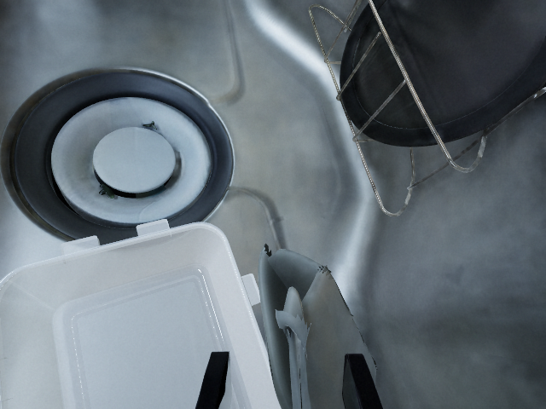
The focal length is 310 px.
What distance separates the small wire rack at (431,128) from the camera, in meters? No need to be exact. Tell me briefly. The distance between the lens and the small wire rack at (431,128) is 0.20 m.
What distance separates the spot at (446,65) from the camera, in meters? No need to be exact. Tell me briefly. The distance between the lens and the spot at (446,65) is 0.22 m.
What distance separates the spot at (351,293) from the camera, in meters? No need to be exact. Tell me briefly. The distance between the lens and the spot at (351,293) is 0.28 m.
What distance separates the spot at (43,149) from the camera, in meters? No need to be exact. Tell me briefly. The distance between the lens and the spot at (43,149) is 0.28 m.
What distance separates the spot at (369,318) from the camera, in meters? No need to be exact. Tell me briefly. The distance between the lens and the spot at (369,318) is 0.26 m.
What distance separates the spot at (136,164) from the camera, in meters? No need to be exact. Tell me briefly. The distance between the lens and the spot at (136,164) is 0.31 m.
